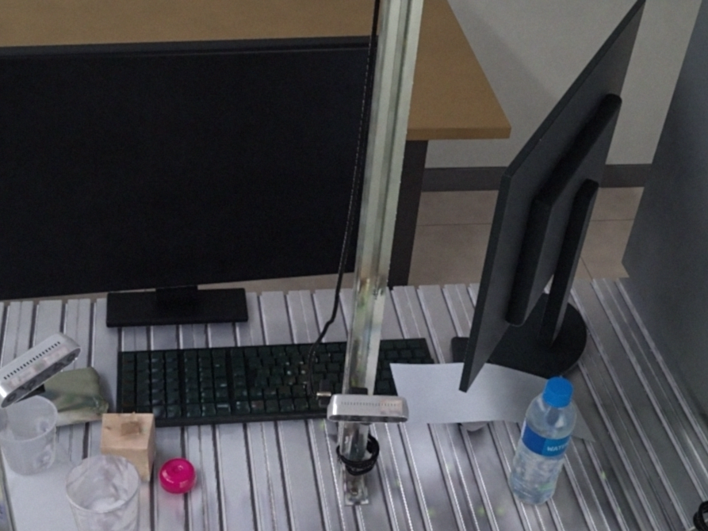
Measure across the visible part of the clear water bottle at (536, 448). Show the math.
Physical span ≈ 5.6 cm
Endpoints: (517, 443), (564, 456)
Apparent span = √((564 - 517)² + (456 - 443)²) = 49 px
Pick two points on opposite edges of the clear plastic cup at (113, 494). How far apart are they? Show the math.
Physical span ≈ 7.9 cm
Endpoints: (72, 511), (140, 485)
Apparent span = √((140 - 72)² + (511 - 485)²) = 73 px
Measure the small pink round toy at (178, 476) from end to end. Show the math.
Physical span ≈ 4.4 cm
Endpoints: (159, 476), (196, 476)
Apparent span = 196 - 159 = 37 px
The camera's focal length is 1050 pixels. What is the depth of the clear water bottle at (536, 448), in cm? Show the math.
Distance = focal length × physical span / apparent span = 1050 × 5.6 / 49 = 120.0 cm
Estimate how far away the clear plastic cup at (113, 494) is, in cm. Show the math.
Distance = focal length × physical span / apparent span = 1050 × 7.9 / 73 = 113.6 cm
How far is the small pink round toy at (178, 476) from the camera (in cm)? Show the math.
Distance = focal length × physical span / apparent span = 1050 × 4.4 / 37 = 124.9 cm
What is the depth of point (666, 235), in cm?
153.1
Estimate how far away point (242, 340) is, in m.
1.482
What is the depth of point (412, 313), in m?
1.555
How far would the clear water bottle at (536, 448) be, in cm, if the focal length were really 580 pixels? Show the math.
Distance = focal length × physical span / apparent span = 580 × 5.6 / 49 = 66.3 cm
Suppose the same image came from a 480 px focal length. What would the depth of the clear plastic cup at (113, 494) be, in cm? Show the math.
Distance = focal length × physical span / apparent span = 480 × 7.9 / 73 = 51.9 cm
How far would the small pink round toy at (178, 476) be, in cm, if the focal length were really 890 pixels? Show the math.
Distance = focal length × physical span / apparent span = 890 × 4.4 / 37 = 105.8 cm
